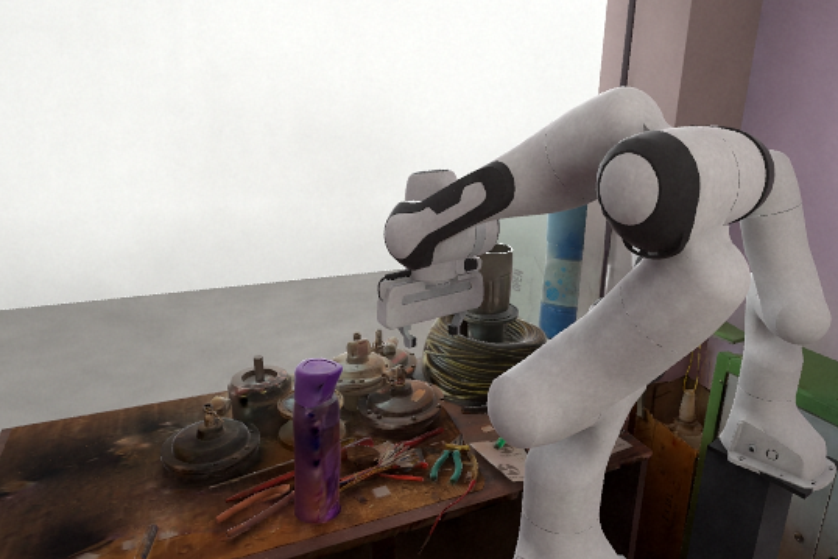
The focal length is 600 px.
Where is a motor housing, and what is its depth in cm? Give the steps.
Location: (246, 388)
Endpoints: (245, 421), (281, 367)
Apparent size = √((281 - 245)² + (421 - 367)²) = 65 px
Actual size ≈ 13.2 cm
Depth = focal length · actual size / apparent size = 600 · 13.2 / 65 = 121.8 cm
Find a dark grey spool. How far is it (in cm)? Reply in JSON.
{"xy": [480, 330], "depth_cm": 152.0}
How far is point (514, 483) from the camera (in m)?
1.151
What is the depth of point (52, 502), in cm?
104.7
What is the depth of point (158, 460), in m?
1.172
